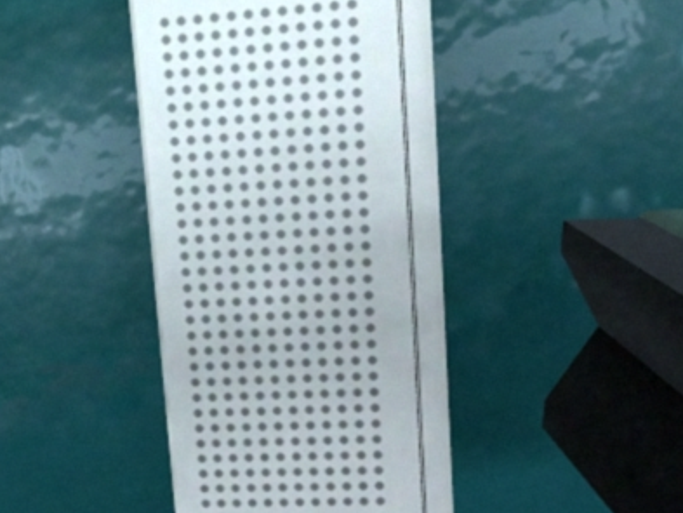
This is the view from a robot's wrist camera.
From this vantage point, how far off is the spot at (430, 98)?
Approximately 166 mm.

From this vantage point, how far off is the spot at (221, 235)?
Approximately 169 mm.

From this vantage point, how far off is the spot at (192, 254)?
Approximately 170 mm.

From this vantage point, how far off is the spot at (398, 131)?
Approximately 166 mm.

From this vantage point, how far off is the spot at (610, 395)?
Approximately 86 mm.

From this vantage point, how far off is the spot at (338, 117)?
Approximately 166 mm.

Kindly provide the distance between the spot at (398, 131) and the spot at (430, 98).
Approximately 8 mm.

